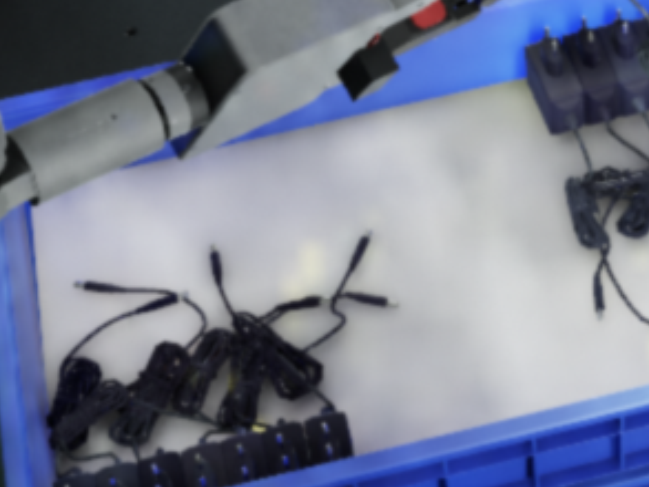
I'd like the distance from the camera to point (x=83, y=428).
1.55 metres

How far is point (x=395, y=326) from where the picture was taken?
1.59 metres

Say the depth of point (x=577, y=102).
1.64 metres

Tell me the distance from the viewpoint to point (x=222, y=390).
1.57 metres

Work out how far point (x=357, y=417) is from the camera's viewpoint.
1.54 metres

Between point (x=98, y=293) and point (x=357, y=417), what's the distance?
0.26 metres

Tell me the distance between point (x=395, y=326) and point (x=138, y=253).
0.24 metres

